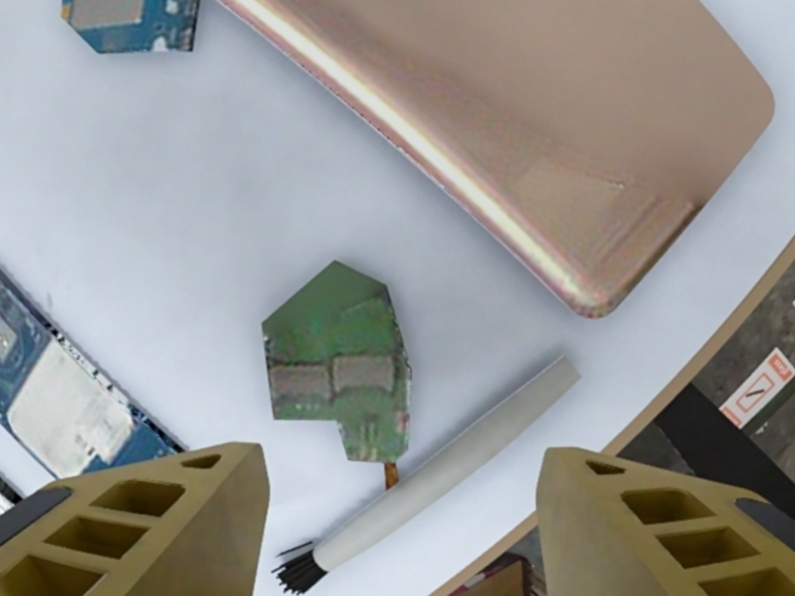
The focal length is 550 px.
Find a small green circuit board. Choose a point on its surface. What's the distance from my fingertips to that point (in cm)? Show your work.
Where the fingertips would meet: at (403, 471), depth ≈ 9.4 cm
Small green circuit board: at (342, 343), depth ≈ 14.2 cm
Forward = object depth - fingertip depth = 14.2 - 9.4 = 4.8 cm
Right of the fingertips ≈ -1.5 cm
Down from the fingertips ≈ -1.9 cm
Distance = √(forward² + right² + down²) = √(4.8² + (-1.5)² + (-1.9)²) = 5.4 cm
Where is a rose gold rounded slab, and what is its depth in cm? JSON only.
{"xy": [473, 57], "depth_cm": 12.0}
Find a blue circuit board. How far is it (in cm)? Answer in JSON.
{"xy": [95, 424], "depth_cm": 14.7}
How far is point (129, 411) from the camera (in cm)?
14.6
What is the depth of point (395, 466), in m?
0.151
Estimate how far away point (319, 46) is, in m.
0.119
